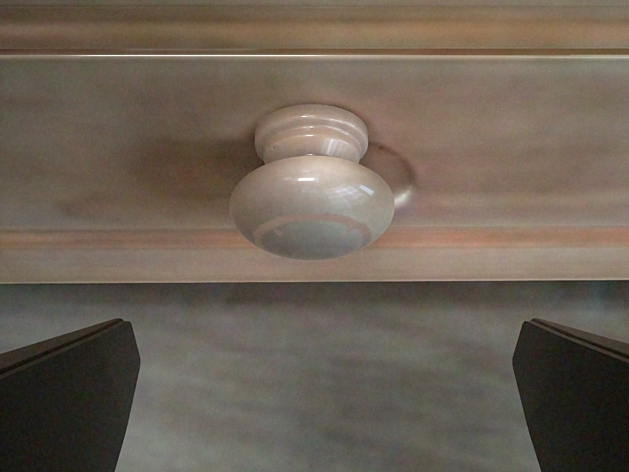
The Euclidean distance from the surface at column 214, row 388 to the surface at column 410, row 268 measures 5.6 inches.
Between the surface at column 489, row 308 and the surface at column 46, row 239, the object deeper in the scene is the surface at column 489, row 308.
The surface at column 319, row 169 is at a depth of 4.5 inches.
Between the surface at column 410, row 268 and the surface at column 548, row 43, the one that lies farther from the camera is the surface at column 410, row 268.
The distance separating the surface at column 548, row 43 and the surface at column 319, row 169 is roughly 1.6 inches.
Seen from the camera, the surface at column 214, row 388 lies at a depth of 12.1 inches.
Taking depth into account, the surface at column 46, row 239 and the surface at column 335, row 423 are 6.4 inches apart.
